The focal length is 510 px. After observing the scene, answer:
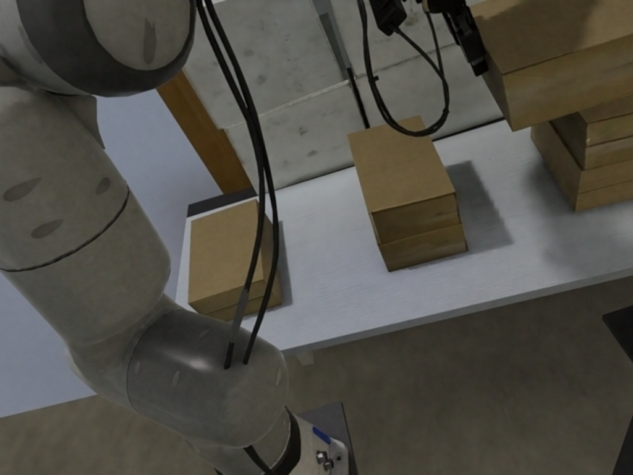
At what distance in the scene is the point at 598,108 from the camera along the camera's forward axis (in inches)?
30.31

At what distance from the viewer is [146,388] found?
0.448m

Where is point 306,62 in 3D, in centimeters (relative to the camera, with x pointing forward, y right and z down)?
(97.8, -1.9, -33.8)

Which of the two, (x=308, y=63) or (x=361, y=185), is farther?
(x=308, y=63)

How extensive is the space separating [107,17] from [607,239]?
839 mm

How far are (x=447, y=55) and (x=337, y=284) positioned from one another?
1.630ft

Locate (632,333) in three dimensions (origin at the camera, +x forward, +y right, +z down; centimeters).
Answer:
(71.3, 44.6, 13.6)

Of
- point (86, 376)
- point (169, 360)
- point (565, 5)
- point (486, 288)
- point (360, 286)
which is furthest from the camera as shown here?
point (360, 286)

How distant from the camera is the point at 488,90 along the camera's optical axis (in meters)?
1.056

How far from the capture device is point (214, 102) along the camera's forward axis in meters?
1.016

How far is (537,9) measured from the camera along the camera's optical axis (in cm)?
75.7

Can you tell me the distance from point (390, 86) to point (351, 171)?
20.9 centimetres

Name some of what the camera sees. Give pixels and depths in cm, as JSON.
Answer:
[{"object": "brown carton", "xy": [403, 206], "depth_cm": 82.0}]

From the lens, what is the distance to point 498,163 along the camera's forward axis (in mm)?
1028

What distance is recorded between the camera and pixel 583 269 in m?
0.824

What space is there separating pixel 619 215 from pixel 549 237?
12.1 cm

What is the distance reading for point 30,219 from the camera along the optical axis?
0.322 metres

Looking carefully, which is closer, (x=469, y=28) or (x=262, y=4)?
(x=469, y=28)
